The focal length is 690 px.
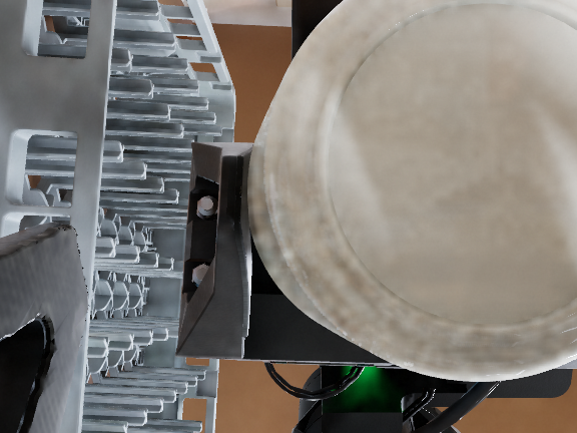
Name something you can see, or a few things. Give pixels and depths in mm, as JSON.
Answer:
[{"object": "white cup", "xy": [485, 168], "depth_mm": 86}]

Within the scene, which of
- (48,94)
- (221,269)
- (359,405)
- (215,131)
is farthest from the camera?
(215,131)

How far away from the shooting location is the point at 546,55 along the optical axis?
0.086 meters

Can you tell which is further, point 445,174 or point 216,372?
point 216,372

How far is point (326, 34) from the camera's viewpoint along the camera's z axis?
0.289 feet

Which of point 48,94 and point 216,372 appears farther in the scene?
point 216,372

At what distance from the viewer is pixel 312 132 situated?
8.7cm

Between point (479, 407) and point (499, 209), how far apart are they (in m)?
0.959

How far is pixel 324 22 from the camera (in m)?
0.090

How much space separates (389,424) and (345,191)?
0.229 meters

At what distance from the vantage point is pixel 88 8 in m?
0.442

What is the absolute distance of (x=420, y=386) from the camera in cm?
31.1

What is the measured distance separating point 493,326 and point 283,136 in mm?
36

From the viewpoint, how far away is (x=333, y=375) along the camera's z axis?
1.059 feet

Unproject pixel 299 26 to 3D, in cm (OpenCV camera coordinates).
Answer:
(0.3, -6.2, 22.7)

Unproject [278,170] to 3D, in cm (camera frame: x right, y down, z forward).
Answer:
(-0.1, -0.6, 8.8)

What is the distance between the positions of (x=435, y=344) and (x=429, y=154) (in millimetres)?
24

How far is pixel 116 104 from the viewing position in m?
0.490
